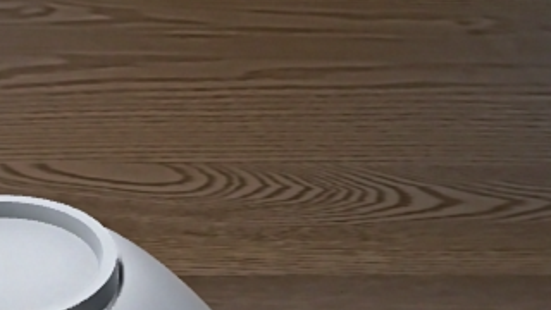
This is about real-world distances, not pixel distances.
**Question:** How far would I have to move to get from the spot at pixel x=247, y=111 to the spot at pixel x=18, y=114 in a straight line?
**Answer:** About 9.9 centimeters

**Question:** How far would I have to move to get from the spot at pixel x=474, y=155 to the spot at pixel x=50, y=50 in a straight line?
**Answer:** About 20.9 centimeters

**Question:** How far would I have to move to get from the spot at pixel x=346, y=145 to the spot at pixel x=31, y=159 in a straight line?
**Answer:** About 13.1 centimeters

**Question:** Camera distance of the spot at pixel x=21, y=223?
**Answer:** About 30.9 centimeters

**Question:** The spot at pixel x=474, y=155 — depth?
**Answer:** About 54.5 centimeters

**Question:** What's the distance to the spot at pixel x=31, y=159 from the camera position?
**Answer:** About 51.8 centimeters

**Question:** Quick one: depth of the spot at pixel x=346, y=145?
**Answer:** About 54.6 centimeters

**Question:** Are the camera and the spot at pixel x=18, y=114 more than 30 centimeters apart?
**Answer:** Yes

